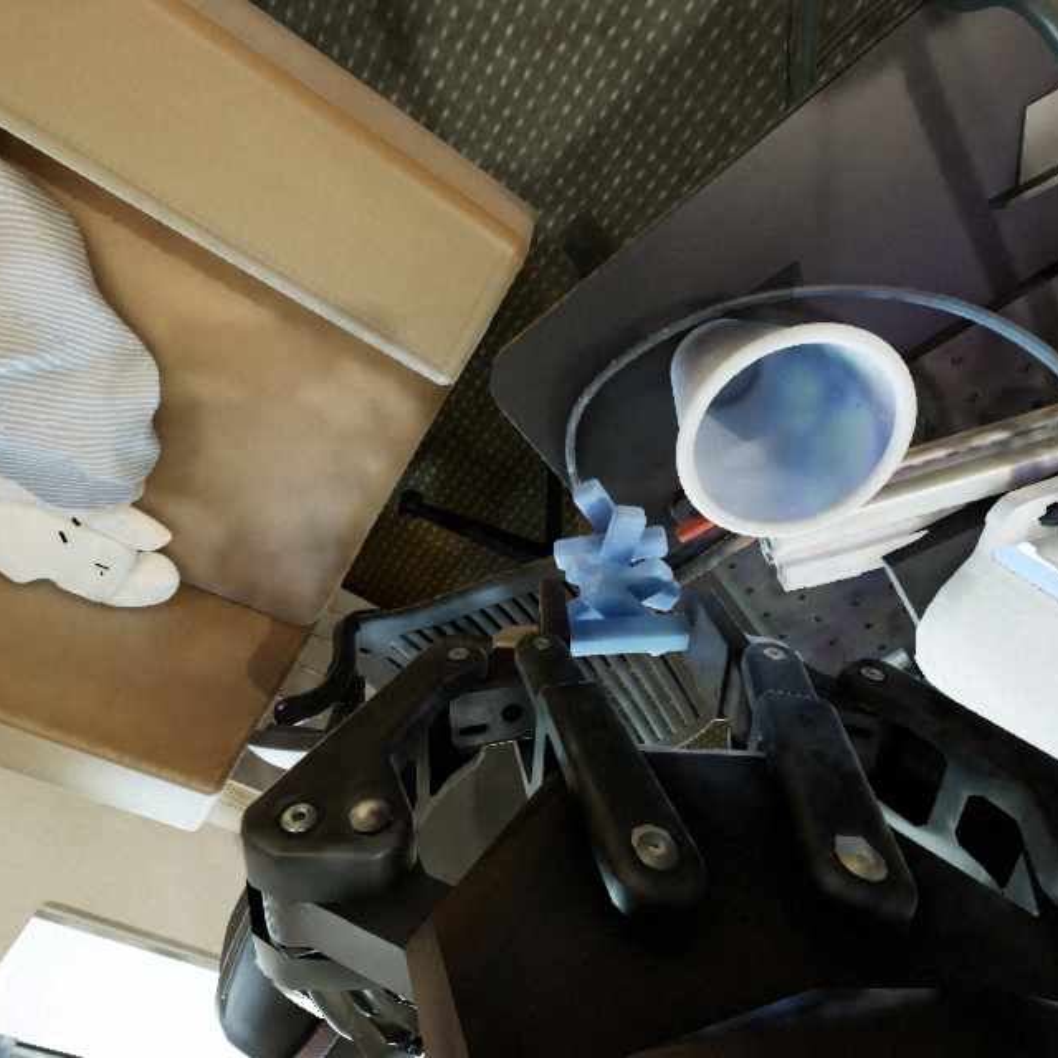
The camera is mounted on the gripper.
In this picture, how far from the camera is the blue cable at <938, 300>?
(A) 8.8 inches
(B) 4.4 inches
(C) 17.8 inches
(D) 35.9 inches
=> A
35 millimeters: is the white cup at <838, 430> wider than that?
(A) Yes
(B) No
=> A
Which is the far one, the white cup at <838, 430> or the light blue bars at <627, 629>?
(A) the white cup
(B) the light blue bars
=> A
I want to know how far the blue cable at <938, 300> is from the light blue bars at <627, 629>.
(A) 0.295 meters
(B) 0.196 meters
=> B
